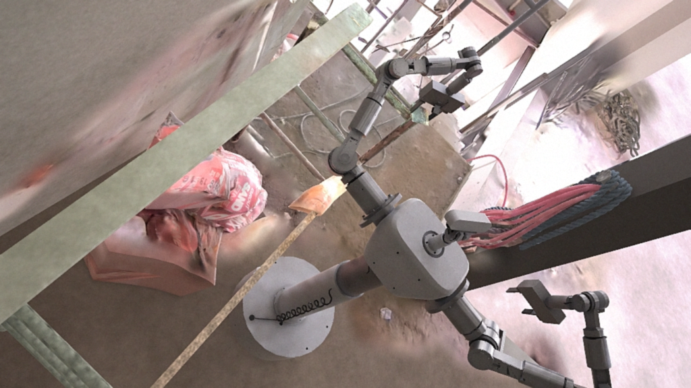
**How far does the camera sit from the pale green plank near (46, 259)? A rough figure will do.**
1.1 meters

**Is the orange sack near (308, 201) farther from the camera than the spot at (26, 322)? (yes/no)**
yes

**Say whether the spot at (240, 105) is located less than 0.8 meters from the camera that shot this. (yes/no)**
no

**What's the depth to the coiled blue rope near (588, 202)? A rough figure will do.**
2.1 meters

**What is the distance between the camera and the spot at (581, 308)? A rough figure will do.**
1.5 meters

**What depth does the camera see the spot at (598, 300) at? A rough figure will do.**
1.5 meters

**Taking the spot at (451, 275) as the reference, how far behind it is the spot at (272, 331) in depth? A rough figure will do.**
0.8 meters

